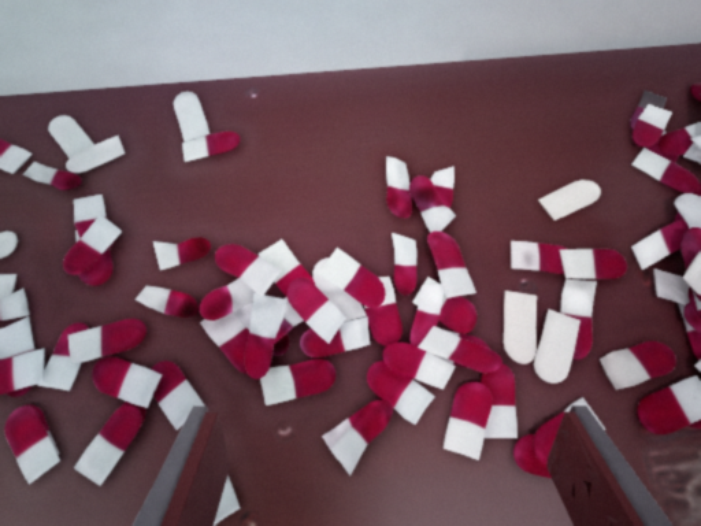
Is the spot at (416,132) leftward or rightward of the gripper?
Right.

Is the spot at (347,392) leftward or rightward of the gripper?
Left.

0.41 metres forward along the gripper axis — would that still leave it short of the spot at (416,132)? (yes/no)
No.

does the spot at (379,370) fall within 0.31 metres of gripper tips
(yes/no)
Yes.

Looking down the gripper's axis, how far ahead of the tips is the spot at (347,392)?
0.138 metres.

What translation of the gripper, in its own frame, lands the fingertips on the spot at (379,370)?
0.011 metres to the right, 0.112 metres down, 0.146 metres forward.

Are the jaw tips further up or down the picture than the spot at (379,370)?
Down.

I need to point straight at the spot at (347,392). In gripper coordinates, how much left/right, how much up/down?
0.012 metres to the left, 0.126 metres down.

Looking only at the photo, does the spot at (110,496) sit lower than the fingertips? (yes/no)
Yes.

